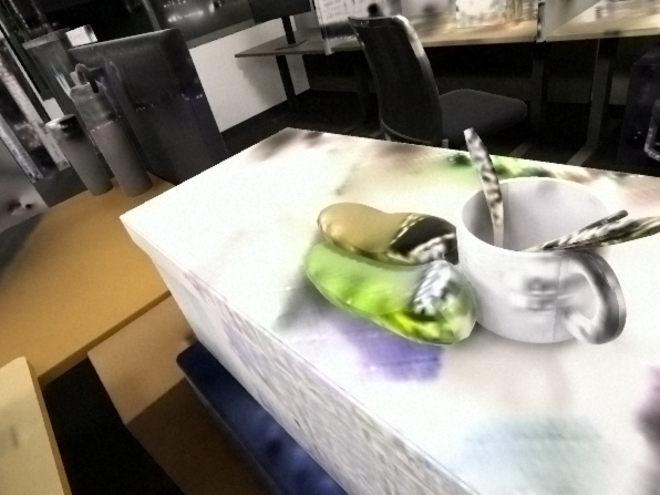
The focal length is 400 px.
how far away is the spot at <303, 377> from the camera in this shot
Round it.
Its depth is about 11 inches.

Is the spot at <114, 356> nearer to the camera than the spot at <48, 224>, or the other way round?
That would be the spot at <114, 356>.

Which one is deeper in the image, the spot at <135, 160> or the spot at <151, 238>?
The spot at <135, 160>, by depth.

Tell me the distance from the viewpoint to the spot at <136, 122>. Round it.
Roughly 52 inches from the viewpoint.

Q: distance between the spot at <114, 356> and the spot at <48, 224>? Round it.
~30 inches

